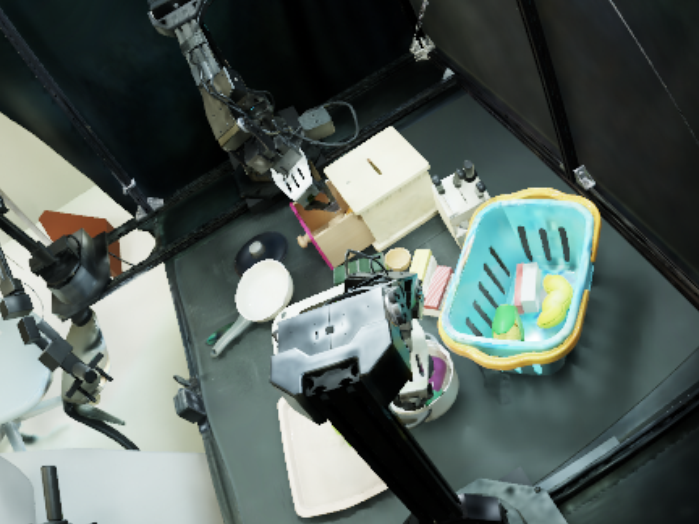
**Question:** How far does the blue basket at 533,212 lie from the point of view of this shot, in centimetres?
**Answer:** 98 centimeters

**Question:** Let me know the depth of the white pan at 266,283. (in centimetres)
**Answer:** 126 centimeters

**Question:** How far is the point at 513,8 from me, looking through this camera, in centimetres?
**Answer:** 95 centimeters

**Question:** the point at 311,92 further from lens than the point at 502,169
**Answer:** Yes

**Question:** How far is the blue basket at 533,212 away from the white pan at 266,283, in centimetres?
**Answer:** 51 centimeters

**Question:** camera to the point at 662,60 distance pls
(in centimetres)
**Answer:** 66 centimeters

